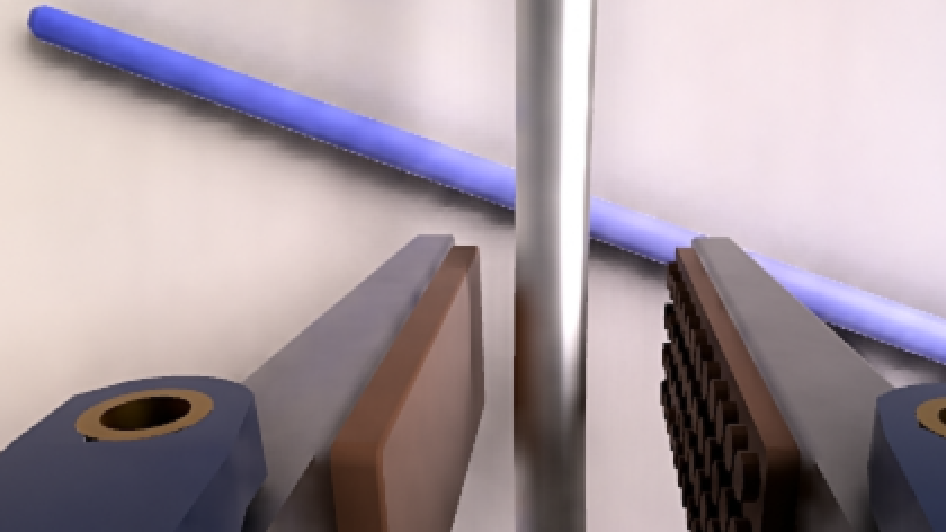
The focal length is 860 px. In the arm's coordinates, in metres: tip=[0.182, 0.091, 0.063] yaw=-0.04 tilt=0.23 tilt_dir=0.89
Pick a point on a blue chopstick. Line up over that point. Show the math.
Blue chopstick: pixel (899, 318)
Spot straight below the gripper: (549, 307)
Error right in the image ~ 0.051 m
Error up in the image ~ -0.001 m
Image right, in the arm's axes = (cos(yaw), sin(yaw)) = (cos(-0.04), sin(-0.04)) = (0.999, -0.040)
Image up, in the arm's axes = (-sin(yaw), cos(yaw)) = (0.040, 0.999)
Move = error right * image right + error up * image up = 0.051 * (0.999, -0.040) + (-0.001) * (0.040, 0.999) = (0.051, -0.003) m
Target = tip + move = (0.182, 0.091) + (0.051, -0.003) = (0.233, 0.088) m
Length of the move = sqrt(0.051**2 + (-0.003)**2) = 0.051 m
Lined up before the move (within 0.02 m)? 0.051 >= 0.02, so no
